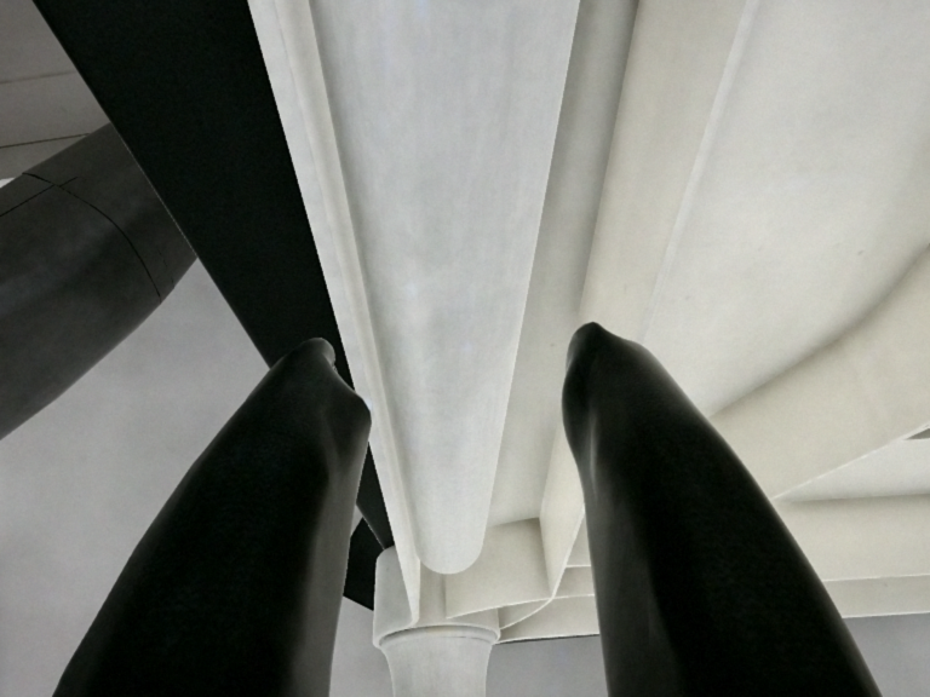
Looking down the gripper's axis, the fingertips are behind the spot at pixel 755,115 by 2 inches.
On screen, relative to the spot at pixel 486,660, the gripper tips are higher.
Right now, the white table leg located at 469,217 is 1 inch from the gripper tips.
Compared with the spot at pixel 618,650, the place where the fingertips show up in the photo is higher.
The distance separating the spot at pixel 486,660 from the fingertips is 9 inches.
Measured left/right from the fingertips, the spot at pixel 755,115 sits 2 inches right.
